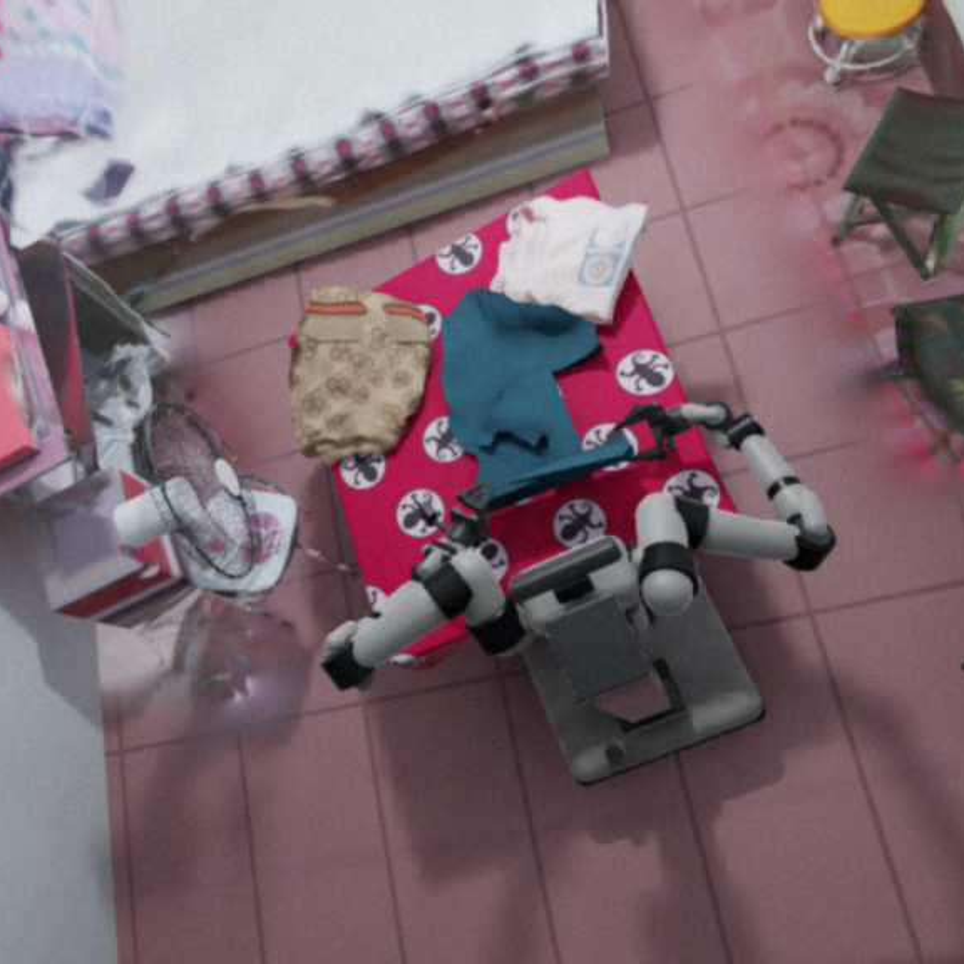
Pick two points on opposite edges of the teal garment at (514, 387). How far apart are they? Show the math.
Physical span ≈ 34.5 cm
Edges: (450, 412), (592, 358)
Span in the image = sqrt((592 - 450)^2 + (412 - 358)^2) = 152 px
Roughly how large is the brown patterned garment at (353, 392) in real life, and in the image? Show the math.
Physical span ≈ 43.0 cm
Edges: (337, 463), (376, 293)
Span in the image = sqrt((376 - 337)^2 + (463 - 293)^2) = 174 px
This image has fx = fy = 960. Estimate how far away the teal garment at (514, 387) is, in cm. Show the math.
Distance = focal length * physical span / span in the image = 960 * 34.5 / 152 = 217.9 cm
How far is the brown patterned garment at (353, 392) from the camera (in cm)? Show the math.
Distance = focal length * physical span / span in the image = 960 * 43.0 / 174 = 237.2 cm
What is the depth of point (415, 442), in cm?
228.5
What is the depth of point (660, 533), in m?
1.61
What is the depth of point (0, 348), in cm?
243.8
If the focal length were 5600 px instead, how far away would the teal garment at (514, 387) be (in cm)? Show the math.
Distance = focal length * physical span / span in the image = 5600 * 34.5 / 152 = 1271.1 cm
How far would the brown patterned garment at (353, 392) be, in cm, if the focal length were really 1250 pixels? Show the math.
Distance = focal length * physical span / span in the image = 1250 * 43.0 / 174 = 308.9 cm
